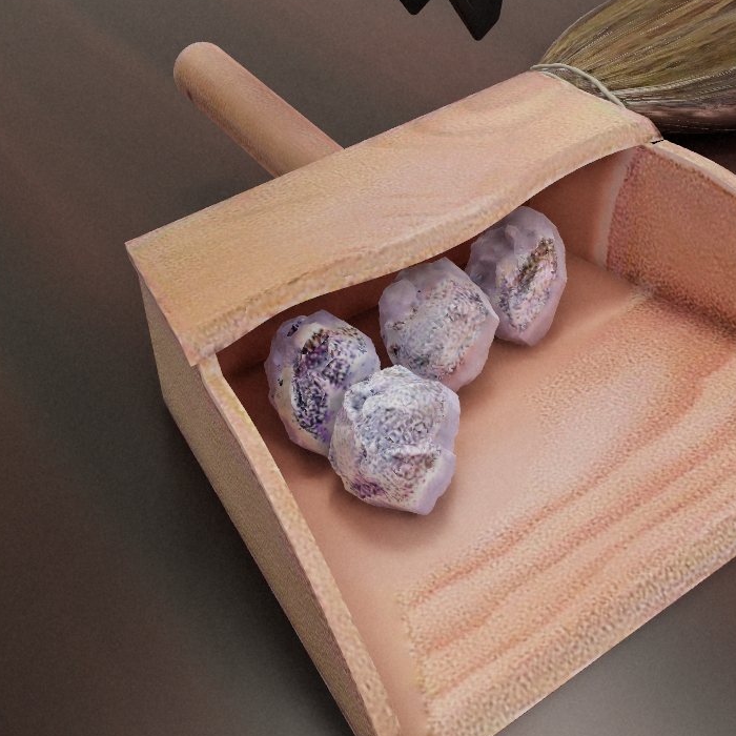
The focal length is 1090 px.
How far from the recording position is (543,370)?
1.167 ft

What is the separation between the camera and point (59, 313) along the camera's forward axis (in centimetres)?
40.7

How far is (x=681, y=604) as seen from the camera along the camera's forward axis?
0.29 metres

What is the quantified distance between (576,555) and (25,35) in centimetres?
43.6

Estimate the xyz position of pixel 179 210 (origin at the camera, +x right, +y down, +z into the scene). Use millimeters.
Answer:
(-76, -64, 453)

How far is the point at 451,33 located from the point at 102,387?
0.940ft

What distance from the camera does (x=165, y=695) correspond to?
0.927ft

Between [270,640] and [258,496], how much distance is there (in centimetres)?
4.2

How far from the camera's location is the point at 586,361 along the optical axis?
35.8 cm

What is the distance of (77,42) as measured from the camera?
1.897 feet

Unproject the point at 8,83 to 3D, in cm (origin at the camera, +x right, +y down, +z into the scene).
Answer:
(-17.3, -13.7, 54.8)

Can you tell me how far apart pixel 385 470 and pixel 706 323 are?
0.454 feet

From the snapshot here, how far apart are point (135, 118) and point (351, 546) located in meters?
0.28

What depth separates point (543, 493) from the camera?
1.037 feet

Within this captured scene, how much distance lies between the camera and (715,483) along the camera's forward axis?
12.33 inches

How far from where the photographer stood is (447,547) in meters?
0.30

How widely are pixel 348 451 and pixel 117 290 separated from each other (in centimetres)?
15.1

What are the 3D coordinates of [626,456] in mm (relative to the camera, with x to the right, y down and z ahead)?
(78, 27, 324)
